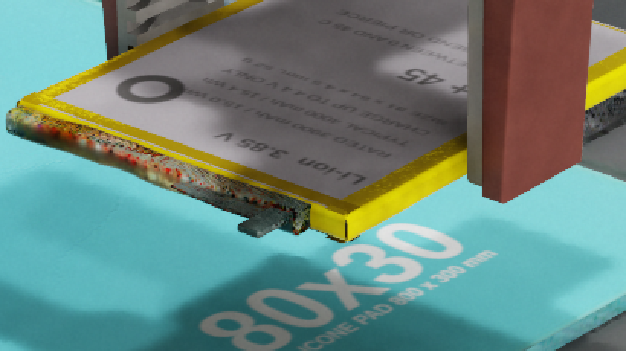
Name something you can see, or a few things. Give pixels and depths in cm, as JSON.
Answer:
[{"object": "battery", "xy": [300, 69], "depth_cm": 55.3}]

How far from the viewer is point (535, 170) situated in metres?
0.53

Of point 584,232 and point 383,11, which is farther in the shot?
point 584,232

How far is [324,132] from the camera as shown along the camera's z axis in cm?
53.3

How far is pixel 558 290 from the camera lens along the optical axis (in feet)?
1.98

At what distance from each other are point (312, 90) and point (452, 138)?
0.03 m

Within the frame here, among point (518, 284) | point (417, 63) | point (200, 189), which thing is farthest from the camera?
point (518, 284)

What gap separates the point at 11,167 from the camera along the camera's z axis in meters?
0.65

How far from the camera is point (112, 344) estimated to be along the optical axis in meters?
0.59

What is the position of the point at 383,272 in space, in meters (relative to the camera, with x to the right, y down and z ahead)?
(0.012, 0.016, 0.611)

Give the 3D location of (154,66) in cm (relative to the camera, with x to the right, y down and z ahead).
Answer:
(-2.4, -1.6, 55.5)

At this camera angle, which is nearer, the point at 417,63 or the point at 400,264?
the point at 417,63

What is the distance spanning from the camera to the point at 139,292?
60.6cm

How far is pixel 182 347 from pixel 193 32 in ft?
0.18

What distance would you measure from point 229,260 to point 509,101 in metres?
0.11

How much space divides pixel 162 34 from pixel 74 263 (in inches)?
2.50

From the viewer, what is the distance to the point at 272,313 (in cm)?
59.8

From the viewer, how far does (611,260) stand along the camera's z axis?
61.4cm
